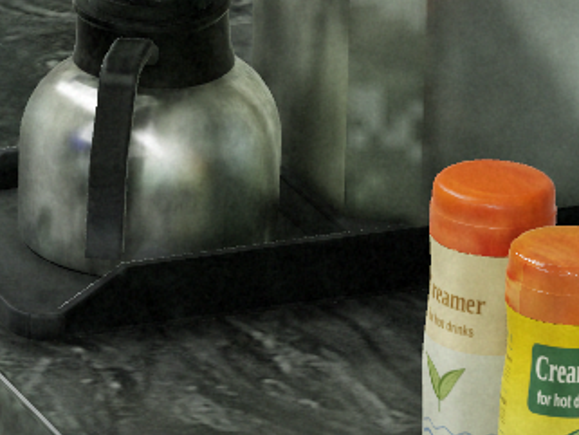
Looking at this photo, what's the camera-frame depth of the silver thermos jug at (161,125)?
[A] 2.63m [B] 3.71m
[B] 3.71m
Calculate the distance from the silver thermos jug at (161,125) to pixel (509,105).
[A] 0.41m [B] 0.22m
[B] 0.22m
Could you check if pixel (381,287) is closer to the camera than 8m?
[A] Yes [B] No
[A] Yes
